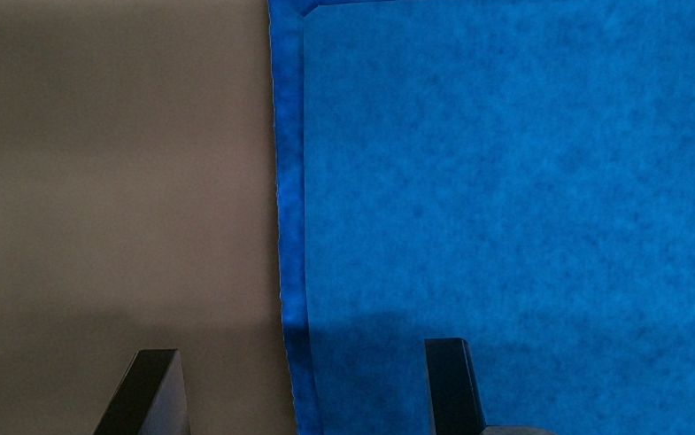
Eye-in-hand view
depth to the point at (142, 159) = 17.7 cm
the point at (498, 188) z-depth = 17.4 cm
viewer distance to the point at (312, 244) = 17.5 cm
